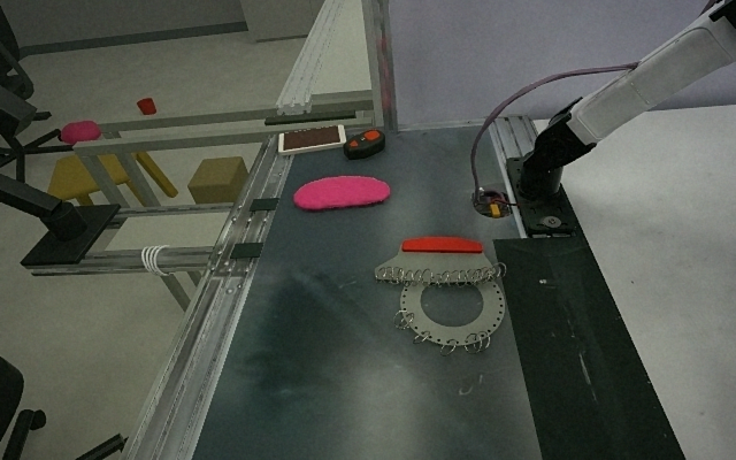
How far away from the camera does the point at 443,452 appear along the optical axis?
0.441 m

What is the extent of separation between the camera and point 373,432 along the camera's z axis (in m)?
0.464

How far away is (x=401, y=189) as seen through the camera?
779 millimetres

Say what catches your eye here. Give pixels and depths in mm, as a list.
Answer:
- black gadget (368, 147): 852 mm
- phone (324, 142): 914 mm
- metal disc (489, 298): 573 mm
- key holder (441, 261): 628 mm

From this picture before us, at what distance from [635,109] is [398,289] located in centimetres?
38.4

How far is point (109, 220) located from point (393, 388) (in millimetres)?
648

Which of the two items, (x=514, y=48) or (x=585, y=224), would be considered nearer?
(x=585, y=224)

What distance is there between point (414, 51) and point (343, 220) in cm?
39.3

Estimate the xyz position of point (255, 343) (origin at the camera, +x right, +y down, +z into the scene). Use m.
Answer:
(-0.151, 0.153, 0.568)

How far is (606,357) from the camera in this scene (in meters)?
0.496

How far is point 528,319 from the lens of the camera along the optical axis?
1.792ft

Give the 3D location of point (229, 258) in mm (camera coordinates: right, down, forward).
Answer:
(-231, 47, 701)

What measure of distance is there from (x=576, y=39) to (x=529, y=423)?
2.376 feet

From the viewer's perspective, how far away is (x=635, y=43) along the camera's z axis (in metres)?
0.816

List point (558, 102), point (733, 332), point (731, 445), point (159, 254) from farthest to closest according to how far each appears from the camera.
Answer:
point (558, 102) → point (159, 254) → point (733, 332) → point (731, 445)

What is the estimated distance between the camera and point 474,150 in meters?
0.563

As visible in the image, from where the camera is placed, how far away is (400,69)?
2.903ft

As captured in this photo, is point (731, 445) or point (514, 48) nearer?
point (731, 445)
